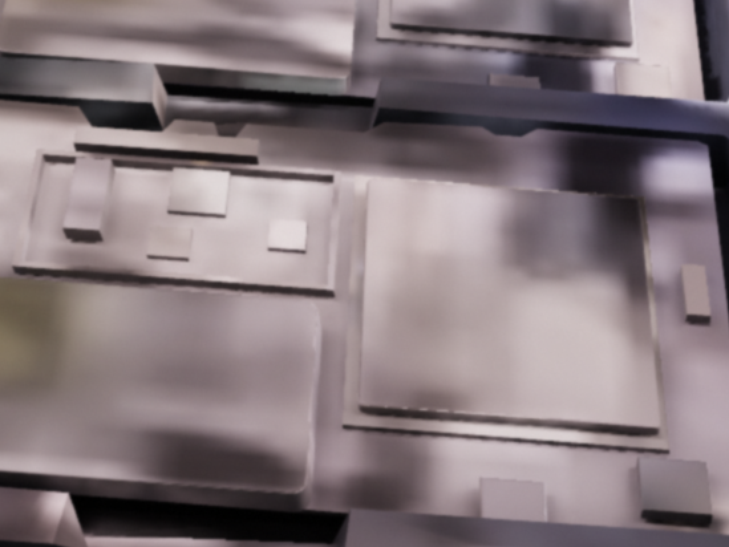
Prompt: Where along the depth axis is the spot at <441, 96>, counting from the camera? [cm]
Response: About 27.4 centimeters

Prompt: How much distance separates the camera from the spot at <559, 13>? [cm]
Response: About 29.3 centimeters

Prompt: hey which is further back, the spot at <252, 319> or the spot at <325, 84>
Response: The spot at <325, 84>

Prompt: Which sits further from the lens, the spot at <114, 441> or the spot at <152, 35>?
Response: The spot at <152, 35>

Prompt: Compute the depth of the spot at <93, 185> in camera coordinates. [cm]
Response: About 25.9 centimeters

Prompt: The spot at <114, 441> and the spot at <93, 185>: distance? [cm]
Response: About 4.8 centimeters

